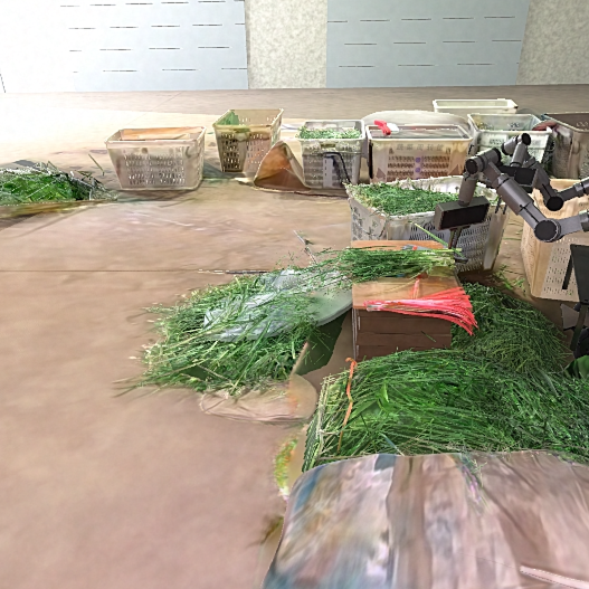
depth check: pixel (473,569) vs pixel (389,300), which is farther pixel (389,300)
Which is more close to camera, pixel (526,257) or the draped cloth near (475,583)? the draped cloth near (475,583)
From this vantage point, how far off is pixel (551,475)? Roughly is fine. 1.2 meters
